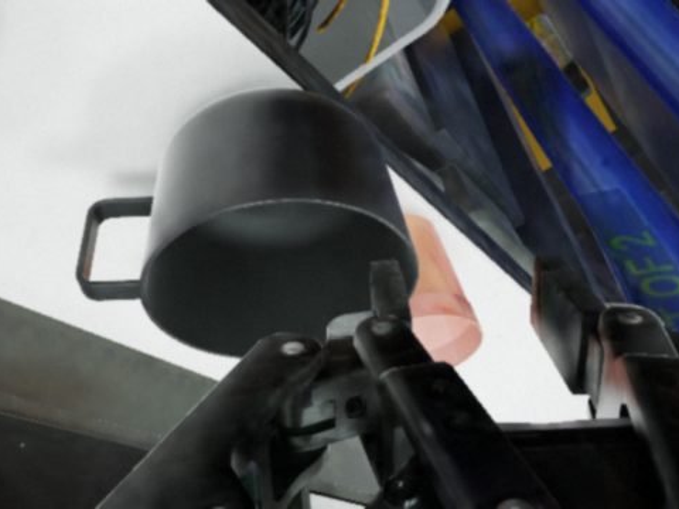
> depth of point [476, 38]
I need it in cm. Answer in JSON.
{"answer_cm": 101.0}
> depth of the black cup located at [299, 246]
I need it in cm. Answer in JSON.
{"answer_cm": 36.8}
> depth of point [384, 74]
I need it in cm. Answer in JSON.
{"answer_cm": 63.4}
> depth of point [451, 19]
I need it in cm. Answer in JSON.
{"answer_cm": 126.6}
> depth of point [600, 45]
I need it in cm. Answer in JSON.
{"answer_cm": 88.5}
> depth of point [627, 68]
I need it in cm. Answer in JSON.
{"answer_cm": 79.7}
